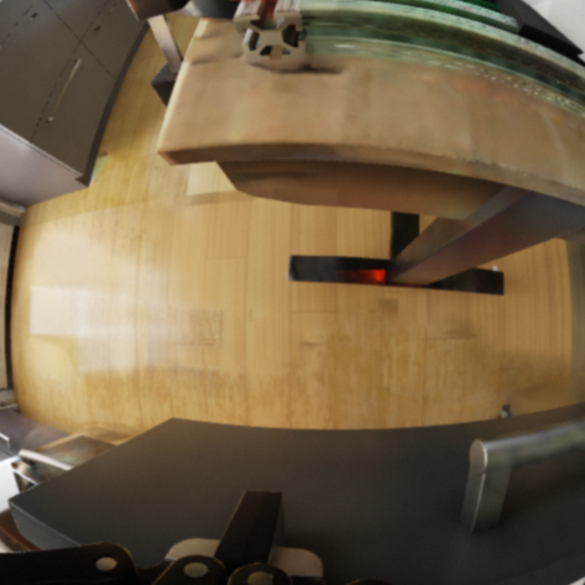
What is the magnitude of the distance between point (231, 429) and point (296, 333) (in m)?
0.71

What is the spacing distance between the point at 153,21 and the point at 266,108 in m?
0.12

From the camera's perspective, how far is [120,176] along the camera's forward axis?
1.06m

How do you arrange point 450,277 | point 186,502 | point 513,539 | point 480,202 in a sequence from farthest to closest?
point 450,277 > point 480,202 > point 186,502 > point 513,539

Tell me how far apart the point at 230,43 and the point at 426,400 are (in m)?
0.95

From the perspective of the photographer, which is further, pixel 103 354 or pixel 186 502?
pixel 103 354

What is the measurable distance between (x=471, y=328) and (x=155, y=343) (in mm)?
1040

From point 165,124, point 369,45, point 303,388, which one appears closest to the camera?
point 369,45

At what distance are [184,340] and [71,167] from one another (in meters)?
0.81

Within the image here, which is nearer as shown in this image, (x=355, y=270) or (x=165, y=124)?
(x=165, y=124)

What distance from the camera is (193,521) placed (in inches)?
3.42

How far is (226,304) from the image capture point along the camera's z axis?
94.4cm

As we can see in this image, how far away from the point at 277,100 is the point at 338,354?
2.633 feet

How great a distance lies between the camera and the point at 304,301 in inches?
35.92

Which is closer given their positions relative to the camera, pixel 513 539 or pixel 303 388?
pixel 513 539

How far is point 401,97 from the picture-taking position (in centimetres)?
14.1

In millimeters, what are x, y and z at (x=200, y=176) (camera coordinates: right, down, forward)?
(-330, -412, 1005)

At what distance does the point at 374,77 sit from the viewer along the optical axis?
14.4 cm

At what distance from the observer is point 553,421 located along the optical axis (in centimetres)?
15.0

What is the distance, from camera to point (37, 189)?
3.261 feet

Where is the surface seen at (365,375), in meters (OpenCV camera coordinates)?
(0.215, 0.246, 0.867)

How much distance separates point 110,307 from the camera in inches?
39.64

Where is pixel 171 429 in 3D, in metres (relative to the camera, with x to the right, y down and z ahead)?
(-0.087, 0.095, 0.188)
